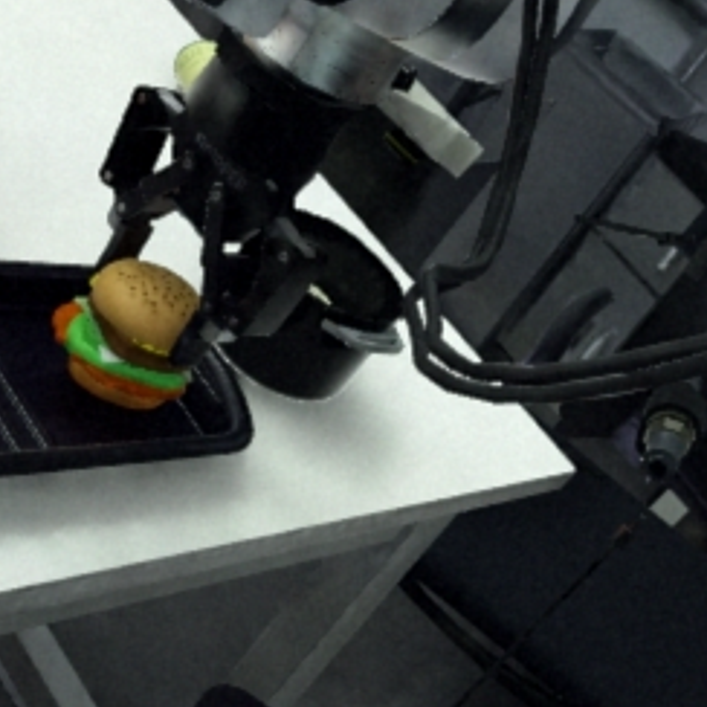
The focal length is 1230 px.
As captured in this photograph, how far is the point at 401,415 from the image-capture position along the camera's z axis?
2.880ft

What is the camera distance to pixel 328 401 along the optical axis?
0.839 m

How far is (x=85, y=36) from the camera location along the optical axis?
3.516 feet

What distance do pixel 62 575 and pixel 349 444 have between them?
262 millimetres

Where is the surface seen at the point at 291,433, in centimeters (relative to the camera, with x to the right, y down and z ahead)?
(-3.9, 5.1, 78.5)

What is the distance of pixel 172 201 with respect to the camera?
2.148ft

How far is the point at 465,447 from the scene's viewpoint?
0.893 metres

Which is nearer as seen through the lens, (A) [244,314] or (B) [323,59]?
(B) [323,59]

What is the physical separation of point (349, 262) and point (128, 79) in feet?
1.011

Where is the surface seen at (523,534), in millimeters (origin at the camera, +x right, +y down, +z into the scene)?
(207, 222, 1484)

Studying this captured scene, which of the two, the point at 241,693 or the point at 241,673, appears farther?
the point at 241,673

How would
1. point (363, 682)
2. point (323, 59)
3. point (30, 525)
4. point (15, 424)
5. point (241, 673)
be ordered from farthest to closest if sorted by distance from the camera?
1. point (363, 682)
2. point (241, 673)
3. point (15, 424)
4. point (30, 525)
5. point (323, 59)

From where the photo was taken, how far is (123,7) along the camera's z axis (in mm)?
1167

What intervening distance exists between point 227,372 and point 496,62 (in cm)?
31.1

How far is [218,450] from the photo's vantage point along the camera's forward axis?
68.1cm

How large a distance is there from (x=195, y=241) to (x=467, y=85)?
1.233m

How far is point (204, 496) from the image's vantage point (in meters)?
0.690
